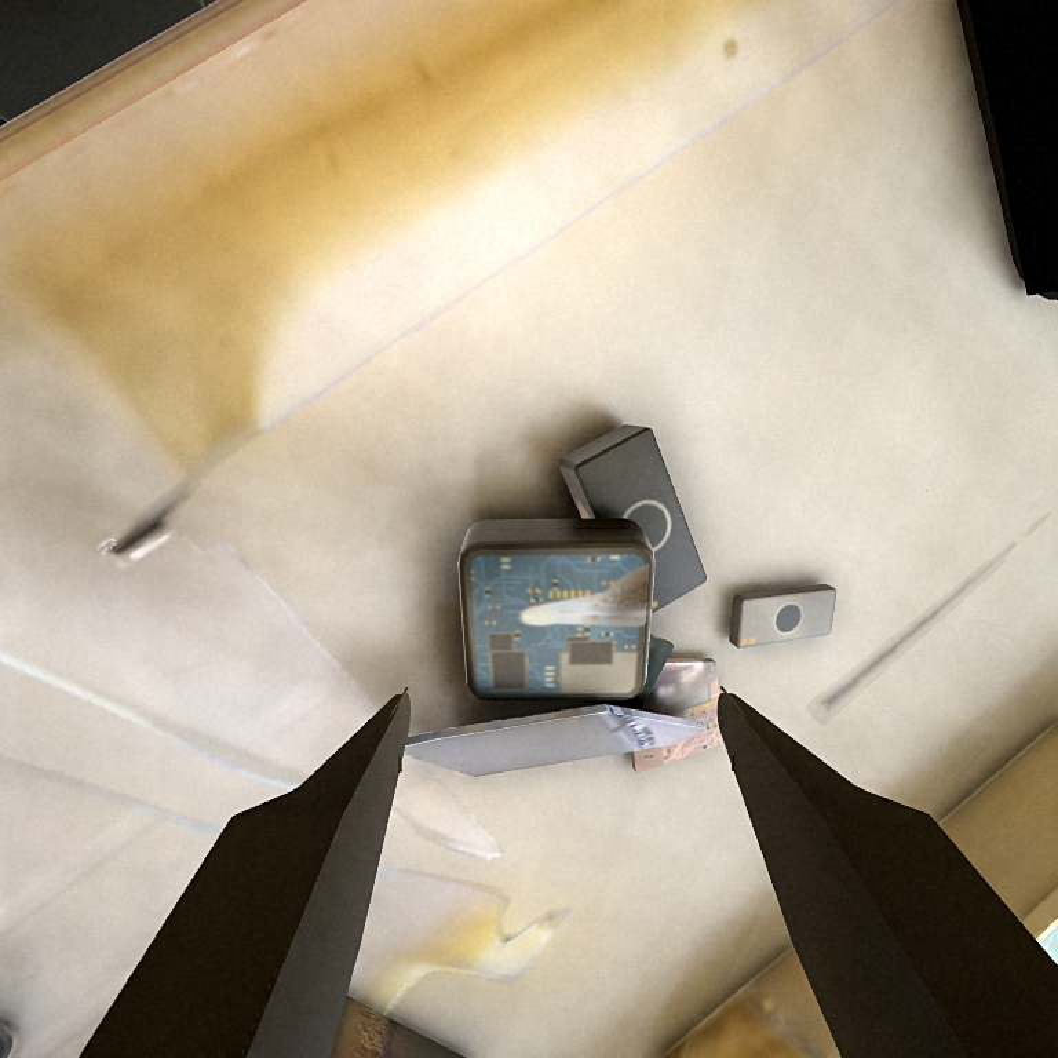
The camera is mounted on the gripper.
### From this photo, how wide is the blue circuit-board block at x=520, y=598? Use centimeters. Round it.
4 cm

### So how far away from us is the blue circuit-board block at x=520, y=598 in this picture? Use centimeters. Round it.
11 cm

